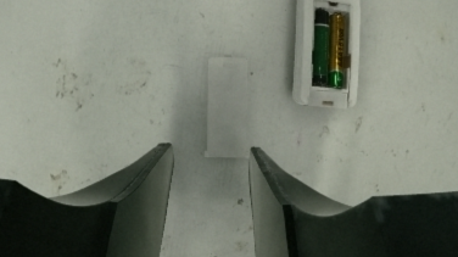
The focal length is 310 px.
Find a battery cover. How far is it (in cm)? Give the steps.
Pixel: (230, 71)
Edge pixels: (226, 156), (229, 54)
Size in the image = sqrt((229 - 226)**2 + (156 - 54)**2) = 102 px
Real size ~ 6.2 cm
Distance = focal length * real size / size in the image = 310 * 6.2 / 102 = 18.8 cm
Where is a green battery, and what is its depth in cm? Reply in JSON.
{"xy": [317, 70], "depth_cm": 16.5}
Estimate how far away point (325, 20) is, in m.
0.160
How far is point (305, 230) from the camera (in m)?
0.066
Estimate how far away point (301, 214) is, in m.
0.069
